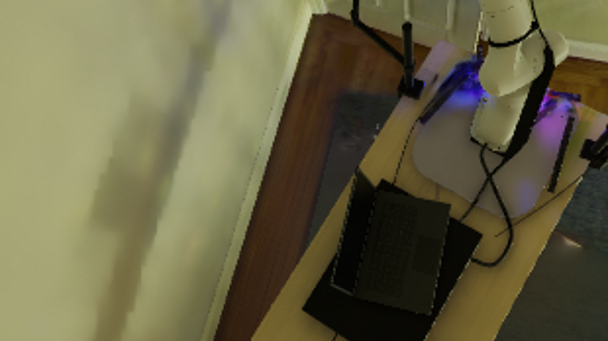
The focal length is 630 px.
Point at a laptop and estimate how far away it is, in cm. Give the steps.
Pixel: (416, 228)
Edges: (378, 303), (403, 196)
Size in pixels = √((403 − 378)² + (303 − 196)²) = 110 px
Physical size ≈ 33.5 cm
Distance from the camera = focal length × physical size / size in pixels = 630 × 33.5 / 110 = 191.9 cm
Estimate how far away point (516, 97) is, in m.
1.83
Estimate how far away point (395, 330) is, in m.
1.84
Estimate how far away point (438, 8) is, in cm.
276.1
